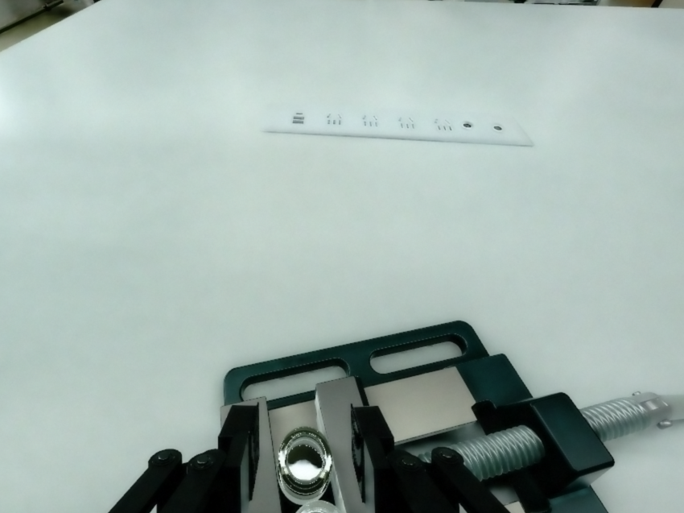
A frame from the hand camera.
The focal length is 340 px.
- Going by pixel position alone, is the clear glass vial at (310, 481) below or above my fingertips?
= below
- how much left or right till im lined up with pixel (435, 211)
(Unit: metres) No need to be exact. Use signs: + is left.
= -0.12
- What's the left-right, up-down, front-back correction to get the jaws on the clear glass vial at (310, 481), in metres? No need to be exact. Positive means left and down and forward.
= [0.00, 0.02, 0.01]
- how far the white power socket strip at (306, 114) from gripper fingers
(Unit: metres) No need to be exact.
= 0.35
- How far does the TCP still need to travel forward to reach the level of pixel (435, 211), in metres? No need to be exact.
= 0.18
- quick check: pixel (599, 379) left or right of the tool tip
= right
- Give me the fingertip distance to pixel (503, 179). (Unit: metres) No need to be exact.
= 0.31
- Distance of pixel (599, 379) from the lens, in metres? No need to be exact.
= 0.19
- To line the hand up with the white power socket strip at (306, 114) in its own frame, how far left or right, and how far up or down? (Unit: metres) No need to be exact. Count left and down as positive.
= [-0.01, -0.20]
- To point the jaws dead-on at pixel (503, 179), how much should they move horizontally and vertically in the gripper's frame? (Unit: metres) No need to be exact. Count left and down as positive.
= [-0.19, -0.11]
